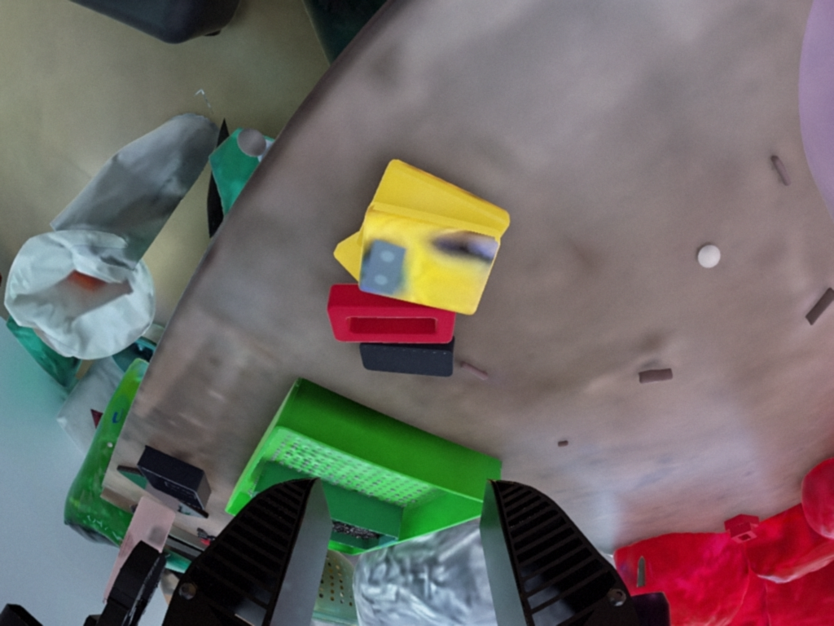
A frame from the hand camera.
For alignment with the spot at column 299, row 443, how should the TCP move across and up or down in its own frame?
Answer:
In the end effector's frame, pointing the fingers straight at the spot at column 299, row 443 calls for a shift of 7.5 cm to the left and 10.3 cm down.
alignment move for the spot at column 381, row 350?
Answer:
1.1 cm to the left and 0.0 cm up, then it's aligned.
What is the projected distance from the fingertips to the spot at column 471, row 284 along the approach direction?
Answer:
About 4.5 cm, forward only.
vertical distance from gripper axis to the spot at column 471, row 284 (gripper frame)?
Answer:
Moving 4.3 cm up aligns it.
